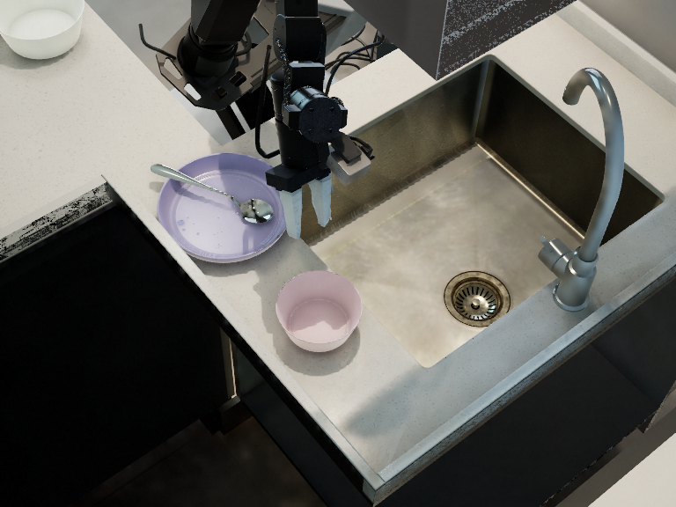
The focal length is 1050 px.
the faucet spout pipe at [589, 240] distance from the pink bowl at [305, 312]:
0.4 m.
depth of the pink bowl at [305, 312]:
1.5 m.
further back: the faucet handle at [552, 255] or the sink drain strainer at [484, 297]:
The sink drain strainer.
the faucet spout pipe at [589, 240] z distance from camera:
1.4 m.
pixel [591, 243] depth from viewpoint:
1.4 m.
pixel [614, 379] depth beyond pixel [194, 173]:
0.7 m.
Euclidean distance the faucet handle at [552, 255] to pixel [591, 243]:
0.1 m.
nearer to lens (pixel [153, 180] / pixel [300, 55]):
Pixel [300, 55].
